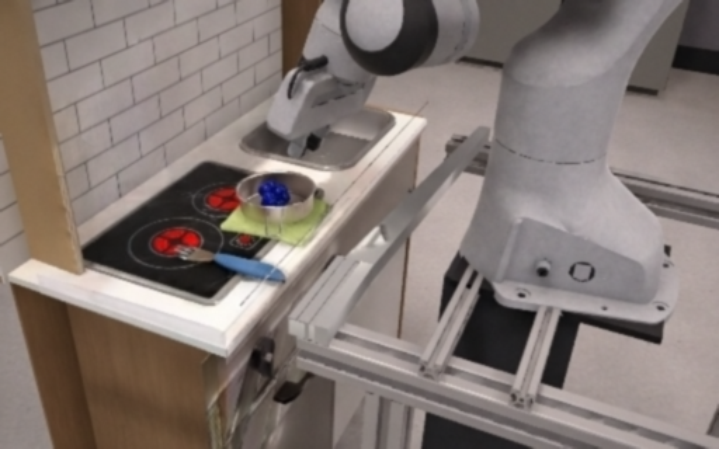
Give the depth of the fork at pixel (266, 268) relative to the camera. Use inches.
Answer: 31.0 inches.
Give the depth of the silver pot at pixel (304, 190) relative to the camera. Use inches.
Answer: 36.9 inches.
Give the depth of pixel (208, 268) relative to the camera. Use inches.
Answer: 31.7 inches.
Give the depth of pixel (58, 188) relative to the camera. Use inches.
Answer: 28.8 inches.
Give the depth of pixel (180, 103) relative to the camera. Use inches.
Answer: 39.8 inches.
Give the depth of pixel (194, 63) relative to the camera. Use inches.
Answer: 40.1 inches.
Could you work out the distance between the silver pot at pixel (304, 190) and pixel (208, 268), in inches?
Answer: 7.5 inches.
